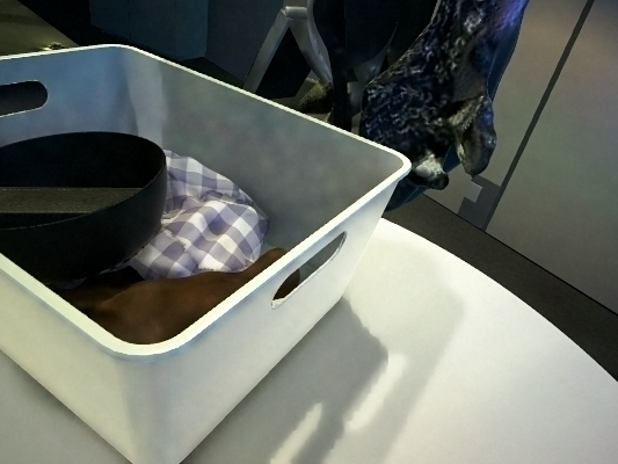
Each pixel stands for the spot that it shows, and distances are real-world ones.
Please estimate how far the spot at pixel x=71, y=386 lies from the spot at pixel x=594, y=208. I get 193.2 cm.
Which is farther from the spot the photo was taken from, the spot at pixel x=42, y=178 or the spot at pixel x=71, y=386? That's the spot at pixel x=42, y=178.
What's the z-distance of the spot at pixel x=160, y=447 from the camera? It's 27.6 cm away.
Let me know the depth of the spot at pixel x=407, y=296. Roughly 50.1 cm.
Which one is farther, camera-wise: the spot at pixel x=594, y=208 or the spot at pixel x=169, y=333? The spot at pixel x=594, y=208 is deeper.
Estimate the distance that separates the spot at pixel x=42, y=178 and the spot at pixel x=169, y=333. About 22.1 cm apart.
